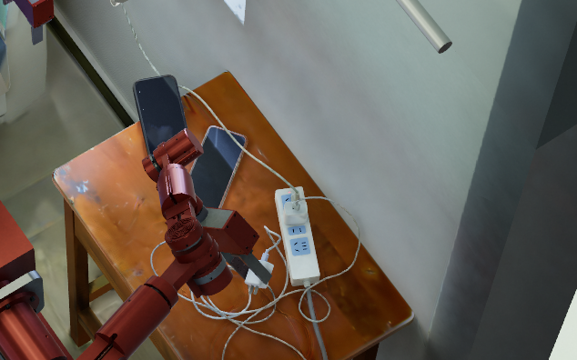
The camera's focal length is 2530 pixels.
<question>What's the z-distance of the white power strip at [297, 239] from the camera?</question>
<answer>About 15.0 feet</answer>
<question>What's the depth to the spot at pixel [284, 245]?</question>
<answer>About 15.1 feet</answer>
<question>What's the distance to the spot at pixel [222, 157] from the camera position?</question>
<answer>About 15.3 feet</answer>
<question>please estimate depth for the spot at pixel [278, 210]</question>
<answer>About 15.1 feet</answer>
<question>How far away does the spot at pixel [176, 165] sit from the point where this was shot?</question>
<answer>About 13.9 feet</answer>
